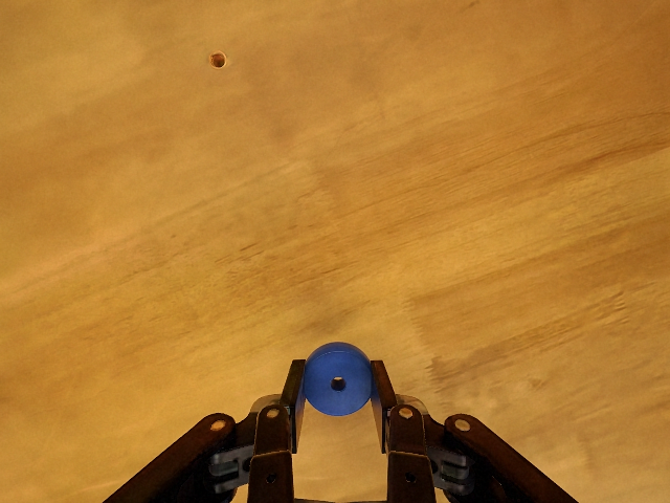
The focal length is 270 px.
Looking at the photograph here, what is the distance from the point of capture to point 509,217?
0.173m

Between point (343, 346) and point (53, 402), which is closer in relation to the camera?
point (343, 346)

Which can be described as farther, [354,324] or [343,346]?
[354,324]

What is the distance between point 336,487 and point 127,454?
0.492 feet

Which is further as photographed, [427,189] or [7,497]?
[7,497]

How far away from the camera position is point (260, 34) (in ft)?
0.525

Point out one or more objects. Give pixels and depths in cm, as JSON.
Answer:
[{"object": "blue disk", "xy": [329, 393], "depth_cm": 14.1}]

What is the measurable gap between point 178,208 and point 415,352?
18.0cm

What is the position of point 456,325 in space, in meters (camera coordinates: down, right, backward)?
(0.049, 0.081, -0.182)

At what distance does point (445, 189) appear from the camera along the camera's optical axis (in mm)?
171

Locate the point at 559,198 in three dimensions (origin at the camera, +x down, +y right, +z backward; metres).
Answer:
(-0.033, 0.141, -0.172)

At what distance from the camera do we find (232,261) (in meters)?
0.176

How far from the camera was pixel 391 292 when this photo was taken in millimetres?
179

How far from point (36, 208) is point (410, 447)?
0.805 feet

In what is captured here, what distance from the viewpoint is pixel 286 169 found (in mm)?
169

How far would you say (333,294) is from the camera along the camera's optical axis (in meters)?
0.179

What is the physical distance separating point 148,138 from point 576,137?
0.857 ft

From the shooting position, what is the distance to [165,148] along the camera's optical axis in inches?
6.61
